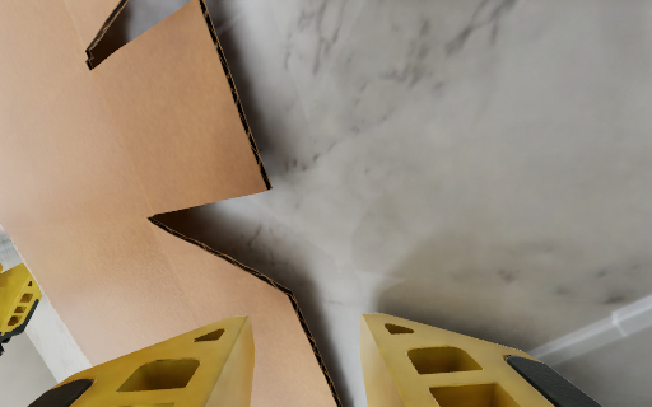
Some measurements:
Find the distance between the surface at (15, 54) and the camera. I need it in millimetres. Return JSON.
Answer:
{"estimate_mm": 137}
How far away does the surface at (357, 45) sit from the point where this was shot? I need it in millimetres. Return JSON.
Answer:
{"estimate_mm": 72}
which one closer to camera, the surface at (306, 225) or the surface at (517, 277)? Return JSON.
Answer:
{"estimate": "surface at (517, 277)"}
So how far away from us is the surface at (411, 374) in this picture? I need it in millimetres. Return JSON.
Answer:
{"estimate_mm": 62}
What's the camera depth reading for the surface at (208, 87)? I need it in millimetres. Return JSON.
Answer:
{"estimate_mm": 86}
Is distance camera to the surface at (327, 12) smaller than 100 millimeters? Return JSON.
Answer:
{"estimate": true}
